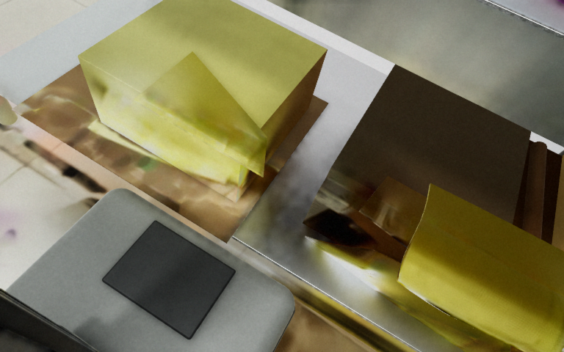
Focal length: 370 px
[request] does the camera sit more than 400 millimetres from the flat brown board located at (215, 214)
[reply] yep
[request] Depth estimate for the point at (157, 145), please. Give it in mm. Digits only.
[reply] 815
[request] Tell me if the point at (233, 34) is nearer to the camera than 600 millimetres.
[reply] nope
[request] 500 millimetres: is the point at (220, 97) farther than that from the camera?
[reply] yep
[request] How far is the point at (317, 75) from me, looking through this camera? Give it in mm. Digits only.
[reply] 907
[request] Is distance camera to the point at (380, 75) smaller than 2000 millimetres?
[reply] yep
